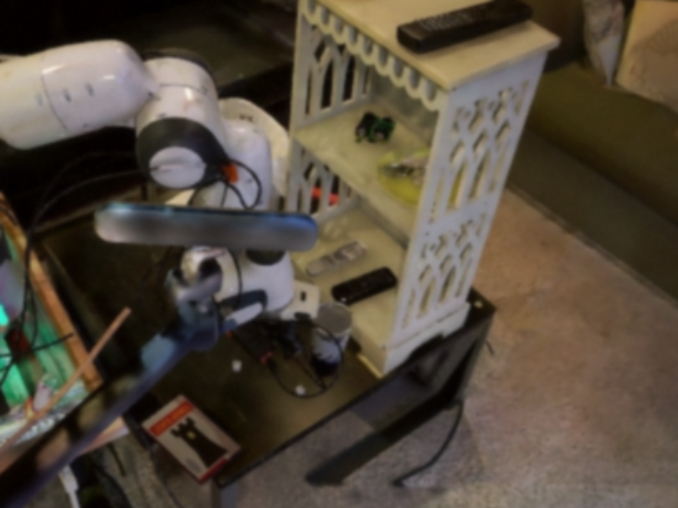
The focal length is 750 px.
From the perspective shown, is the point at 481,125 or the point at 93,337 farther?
the point at 93,337

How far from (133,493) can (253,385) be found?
47.9 centimetres

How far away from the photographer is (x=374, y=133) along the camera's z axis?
1.518 metres

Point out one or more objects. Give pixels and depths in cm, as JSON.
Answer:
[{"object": "black remote", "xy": [499, 12], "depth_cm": 123.1}, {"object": "green toy vehicle", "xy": [369, 127], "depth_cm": 152.7}, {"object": "yellow-green plate", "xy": [409, 195], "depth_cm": 144.2}, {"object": "tower quest box", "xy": [190, 452], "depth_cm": 142.7}]

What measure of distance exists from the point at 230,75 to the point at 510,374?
128.7 centimetres

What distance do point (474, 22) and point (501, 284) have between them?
1361 mm

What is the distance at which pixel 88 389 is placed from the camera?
1163 millimetres

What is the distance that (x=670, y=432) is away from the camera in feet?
6.836

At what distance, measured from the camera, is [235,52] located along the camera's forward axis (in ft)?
8.233

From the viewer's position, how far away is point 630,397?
2159 mm

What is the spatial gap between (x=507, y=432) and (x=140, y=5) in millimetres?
1864

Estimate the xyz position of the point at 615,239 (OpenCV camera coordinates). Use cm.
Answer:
(92.0, -4.6, 249.1)

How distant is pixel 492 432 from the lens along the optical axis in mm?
2019

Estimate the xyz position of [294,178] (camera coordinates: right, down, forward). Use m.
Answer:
(-0.098, -0.167, 1.657)

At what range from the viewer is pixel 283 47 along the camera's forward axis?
2.578 metres

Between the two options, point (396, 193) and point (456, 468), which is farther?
point (456, 468)

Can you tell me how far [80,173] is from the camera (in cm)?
220.7

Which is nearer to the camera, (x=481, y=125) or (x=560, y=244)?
(x=481, y=125)
